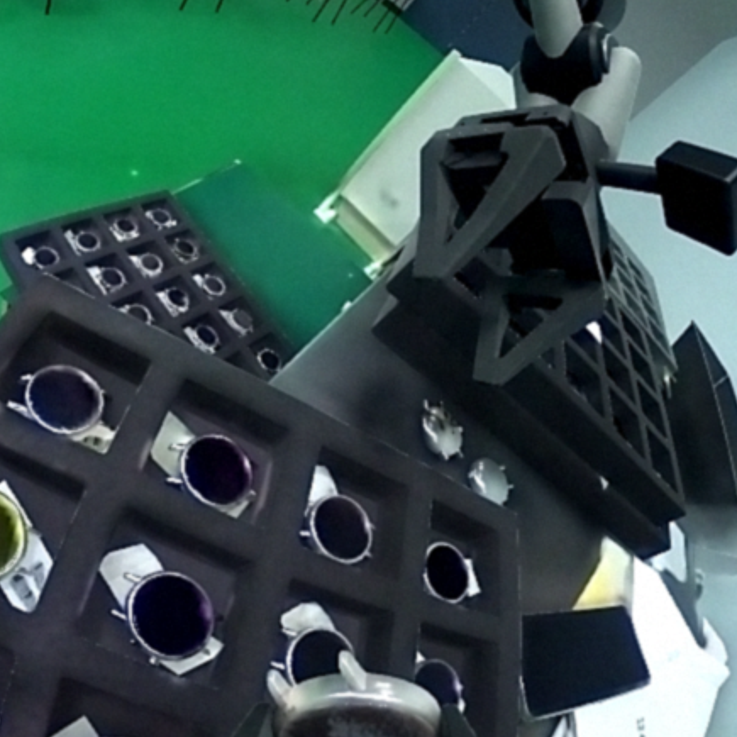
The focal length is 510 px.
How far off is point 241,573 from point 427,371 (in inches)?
9.45

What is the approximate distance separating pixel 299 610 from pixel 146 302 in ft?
1.873

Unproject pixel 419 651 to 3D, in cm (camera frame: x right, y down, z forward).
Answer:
(2.9, 16.4, 26.2)

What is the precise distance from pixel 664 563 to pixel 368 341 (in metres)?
0.472

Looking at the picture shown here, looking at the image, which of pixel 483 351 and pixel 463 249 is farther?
pixel 483 351

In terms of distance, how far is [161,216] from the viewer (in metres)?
0.780

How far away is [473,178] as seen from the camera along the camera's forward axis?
0.690 feet

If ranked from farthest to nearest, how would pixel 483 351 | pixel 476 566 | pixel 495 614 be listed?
pixel 476 566
pixel 495 614
pixel 483 351

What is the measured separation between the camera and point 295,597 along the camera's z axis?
0.236 m

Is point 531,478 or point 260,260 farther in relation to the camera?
point 260,260

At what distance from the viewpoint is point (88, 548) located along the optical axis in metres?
0.166

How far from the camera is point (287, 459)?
0.805 feet

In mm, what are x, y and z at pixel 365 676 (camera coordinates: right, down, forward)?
(-1, 65, 94)

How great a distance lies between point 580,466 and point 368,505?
0.763 ft

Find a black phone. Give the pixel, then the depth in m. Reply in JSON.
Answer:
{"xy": [566, 644], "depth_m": 0.320}

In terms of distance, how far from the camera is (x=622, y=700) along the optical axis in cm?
32.1

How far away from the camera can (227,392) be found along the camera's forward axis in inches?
9.66

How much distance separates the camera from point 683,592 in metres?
0.527
